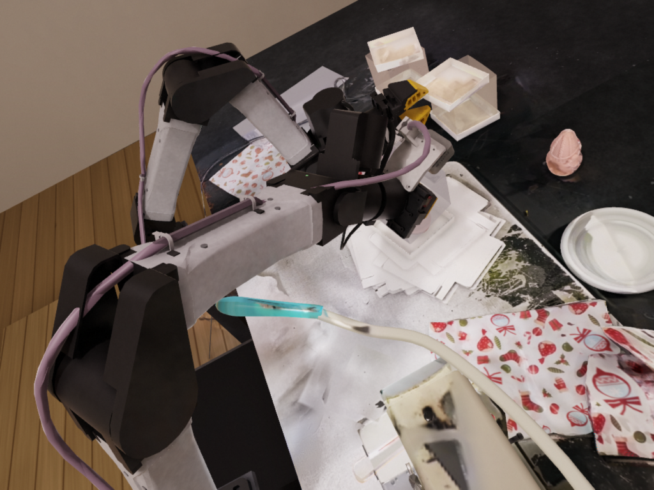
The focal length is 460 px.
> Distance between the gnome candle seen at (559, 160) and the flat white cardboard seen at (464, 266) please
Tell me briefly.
~25.5 cm
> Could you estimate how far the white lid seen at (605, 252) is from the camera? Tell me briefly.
That's 68.9 cm.
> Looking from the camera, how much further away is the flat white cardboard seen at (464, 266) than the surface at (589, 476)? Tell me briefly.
19.3 cm behind.
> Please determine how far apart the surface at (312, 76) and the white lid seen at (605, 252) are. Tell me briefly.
Approximately 82.8 cm.
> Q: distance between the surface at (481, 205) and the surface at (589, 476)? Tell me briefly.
Somewhere around 41.7 cm.
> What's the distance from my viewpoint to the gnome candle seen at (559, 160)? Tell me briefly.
About 76.9 cm.
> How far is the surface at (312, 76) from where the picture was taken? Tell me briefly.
Roughly 120.4 cm.
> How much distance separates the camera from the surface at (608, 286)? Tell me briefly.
Approximately 64.5 cm.
